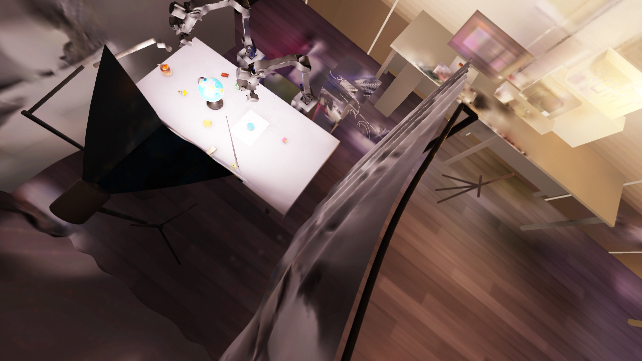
Which of the globe at (211, 84) and point (90, 128) is the camera farther from? Answer in a sentence.

My answer is the globe at (211, 84).

Can you tell if point (247, 136) is more than 11 ft away from the camera? Return a boolean.

False

Estimate the depth separation of point (299, 110) relative to point (271, 200). Measure in feet. A rough figure will do. Answer in a sentence.

It's 1 ft deeper.

Which has the larger distance to the camera, point (283, 129) or point (155, 132)? Answer in a sentence.

Point (283, 129), it's more distant.

i need the depth for point (205, 56)
Measure in feet. A rough figure will do. Answer in a sentence.

It's about 6 ft away.

In the actual world, point (90, 128) is how far from point (271, 200) in feet? A rough figure will do. Tell me briefly.

Approximately 3 ft.

The globe at (211, 84) to point (247, 136), how far in feet? A rough figure will do. Tell me briefly.

Estimated: 1 ft.

